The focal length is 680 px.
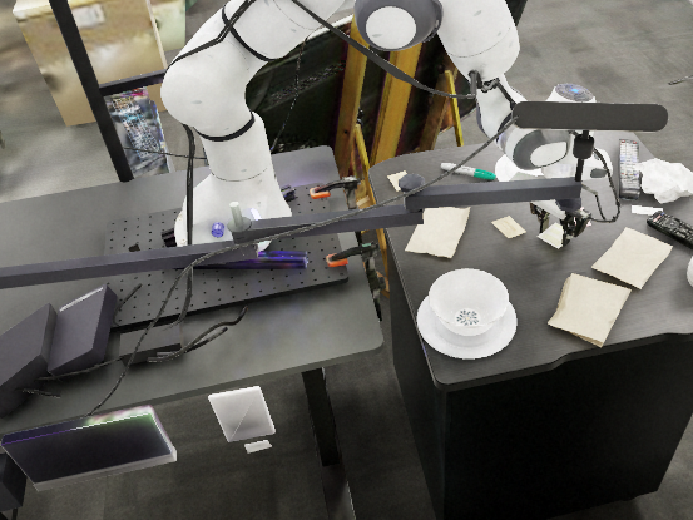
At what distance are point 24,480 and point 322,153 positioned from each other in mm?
887

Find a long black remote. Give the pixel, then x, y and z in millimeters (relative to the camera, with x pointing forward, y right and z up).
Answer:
(629, 147), at (1591, 683, 272)

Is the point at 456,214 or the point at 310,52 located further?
the point at 310,52

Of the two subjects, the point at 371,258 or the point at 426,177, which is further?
the point at 426,177

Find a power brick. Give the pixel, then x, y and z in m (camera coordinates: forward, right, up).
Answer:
(20,358), at (1.159, -0.529, -0.161)

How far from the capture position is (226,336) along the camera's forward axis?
1.23m

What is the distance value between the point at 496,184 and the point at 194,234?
65.6 cm

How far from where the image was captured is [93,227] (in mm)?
1480

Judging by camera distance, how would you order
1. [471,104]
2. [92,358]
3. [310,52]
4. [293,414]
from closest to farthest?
[92,358], [310,52], [293,414], [471,104]

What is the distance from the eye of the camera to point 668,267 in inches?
52.51

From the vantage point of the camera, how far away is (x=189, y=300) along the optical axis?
48.16 inches

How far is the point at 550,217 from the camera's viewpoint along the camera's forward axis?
1.48 m

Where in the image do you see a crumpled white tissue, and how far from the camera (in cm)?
[654, 176], 148.0 cm

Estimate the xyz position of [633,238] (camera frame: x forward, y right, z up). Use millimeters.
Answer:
(1397, 606, 45)

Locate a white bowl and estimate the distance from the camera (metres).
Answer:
(466,298), 1.304 metres

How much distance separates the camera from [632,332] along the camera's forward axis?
122.6 centimetres

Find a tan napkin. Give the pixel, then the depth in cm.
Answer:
(633, 246), 138.1 cm

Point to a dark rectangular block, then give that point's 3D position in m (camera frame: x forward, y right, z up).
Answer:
[97, 311], at (1.230, -0.434, -0.089)

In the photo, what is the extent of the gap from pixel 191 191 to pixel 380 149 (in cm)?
136.0

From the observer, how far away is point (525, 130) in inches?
45.48

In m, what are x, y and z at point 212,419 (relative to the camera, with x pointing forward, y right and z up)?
(2.222, -0.424, -0.506)

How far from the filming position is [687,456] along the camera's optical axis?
1.95m

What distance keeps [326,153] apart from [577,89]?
2.053 feet
